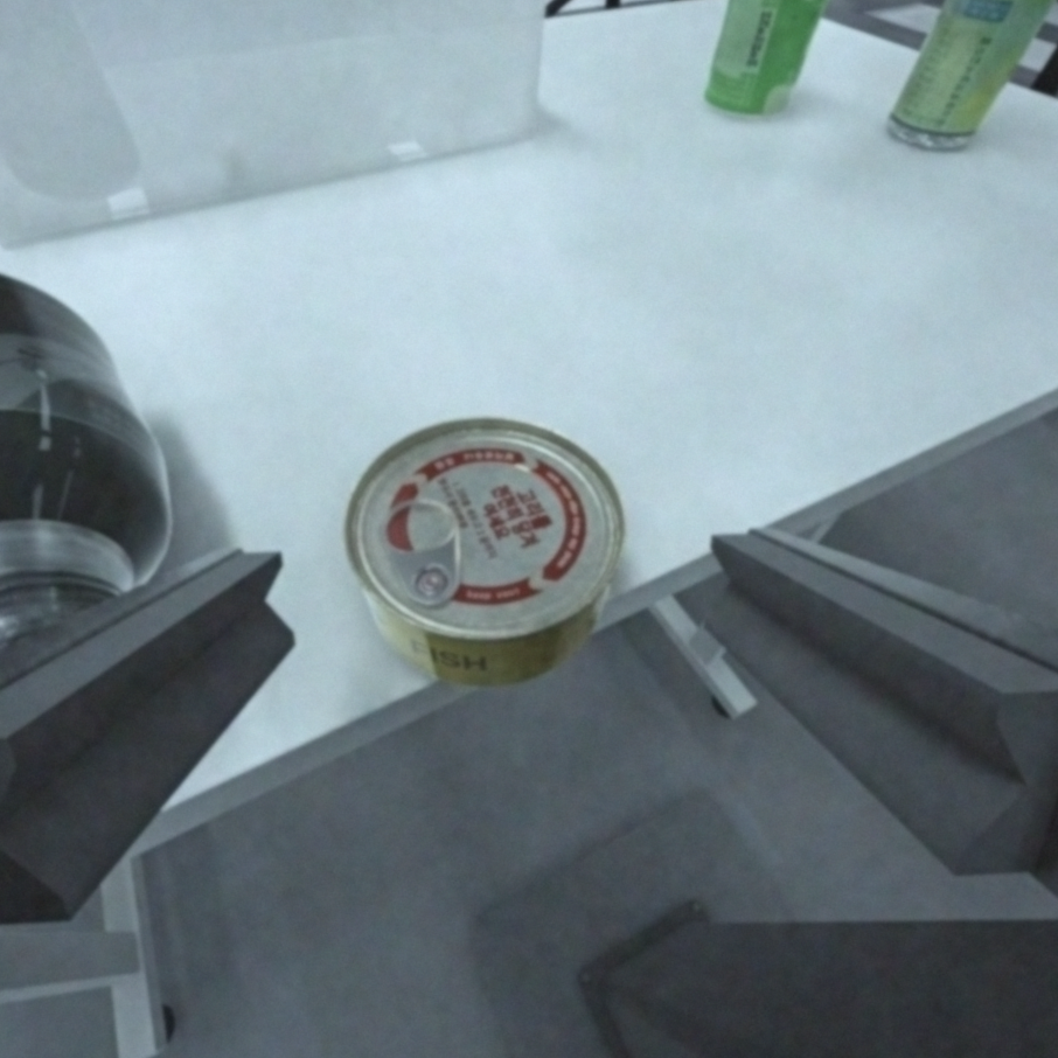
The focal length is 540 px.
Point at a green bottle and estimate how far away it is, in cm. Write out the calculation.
Location: (751, 27)
Opposite edges: (720, 30), (807, 53)
Apparent size = sqrt((807 - 720)^2 + (53 - 30)^2) = 90 px
Physical size: about 6.0 cm
Depth = focal length * physical size / apparent size = 540 * 6.0 / 90 = 36.0 cm
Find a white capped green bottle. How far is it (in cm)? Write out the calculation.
Location: (944, 91)
Opposite edges: (932, 26), (1012, 74)
Apparent size = sqrt((1012 - 932)^2 + (74 - 26)^2) = 93 px
Physical size: about 5.7 cm
Depth = focal length * physical size / apparent size = 540 * 5.7 / 93 = 33.1 cm
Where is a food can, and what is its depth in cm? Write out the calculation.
Location: (526, 502)
Opposite edges: (369, 602), (618, 489)
Apparent size = sqrt((618 - 369)^2 + (602 - 489)^2) = 273 px
Physical size: about 7.6 cm
Depth = focal length * physical size / apparent size = 540 * 7.6 / 273 = 15.0 cm
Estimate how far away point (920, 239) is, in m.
0.296
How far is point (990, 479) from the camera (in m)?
1.271
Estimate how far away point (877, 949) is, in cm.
32.7
